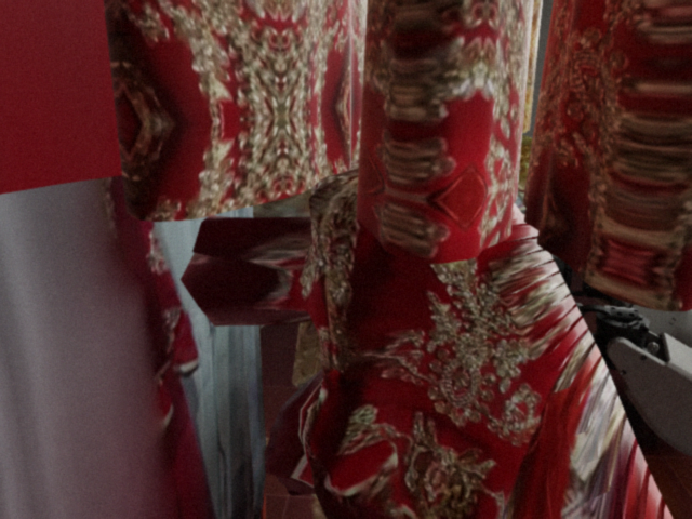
Prompt: What's the range from the camera to the spot at pixel (133, 185)? Answer in centimeters.
Response: 35.0

Prompt: How far would I have to move to get from the spot at pixel (293, 85) to the hanging gown near (418, 104) in a straight line? Answer in centimeters.
Response: 12.2

Prompt: What is the Euclidean distance between the spot at pixel (250, 201) and the spot at pixel (316, 210)? Answer in centimeters.
Response: 21.8

Prompt: Need to know if the spot at pixel (293, 85) is further from the camera than the hanging gown near (418, 104). Yes or no?
Response: yes

Prompt: Report the depth value at the spot at pixel (85, 168). Answer in centimeters.
Response: 41.1

